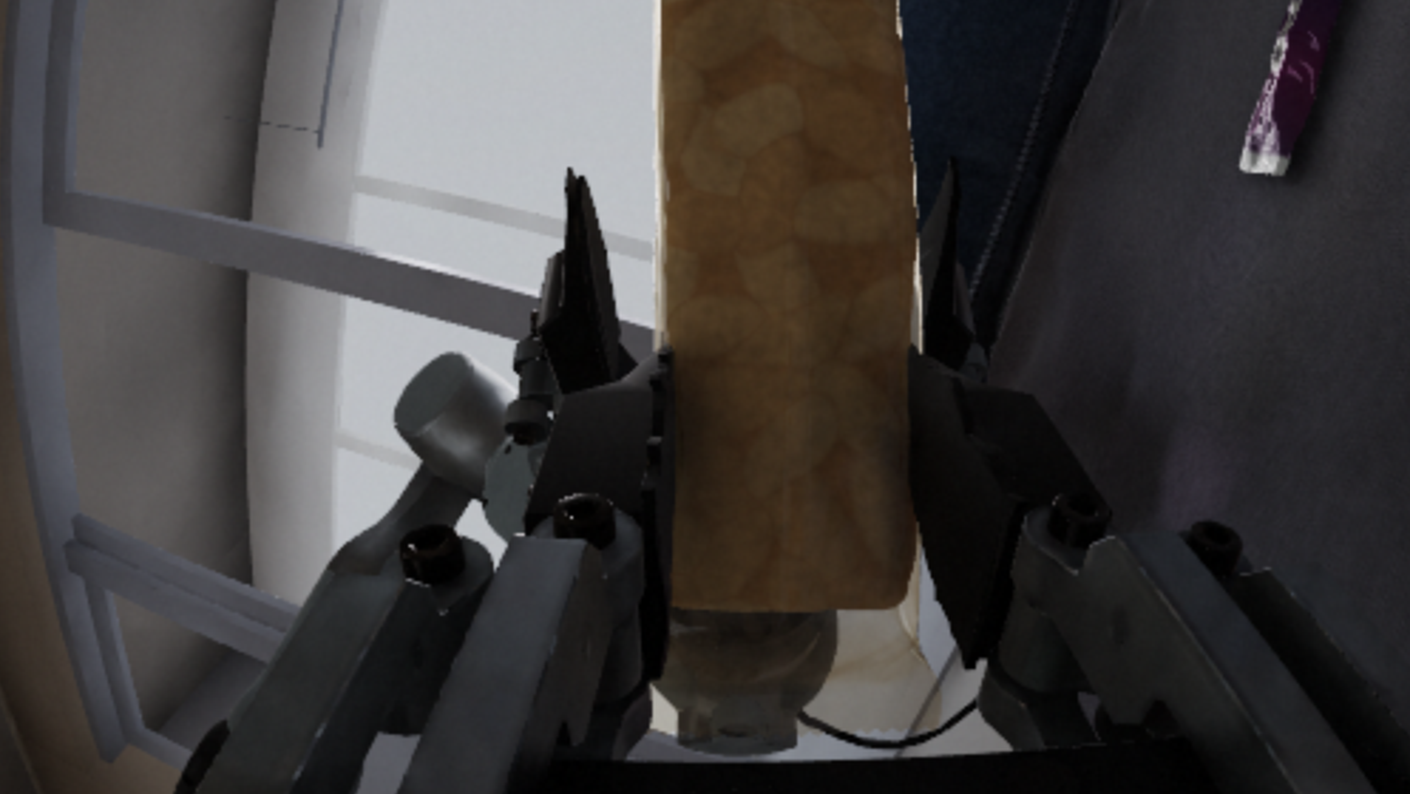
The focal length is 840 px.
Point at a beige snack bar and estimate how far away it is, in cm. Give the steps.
Location: (758, 327)
Edges: (655, 315), (921, 307)
Apparent size = sqrt((921 - 655)^2 + (315 - 307)^2) = 266 px
Actual size ≈ 3.7 cm
Distance = focal length * actual size / apparent size = 840 * 3.7 / 266 = 11.7 cm
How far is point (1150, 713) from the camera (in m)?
0.055
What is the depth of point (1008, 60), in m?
0.471
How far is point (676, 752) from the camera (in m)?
1.866
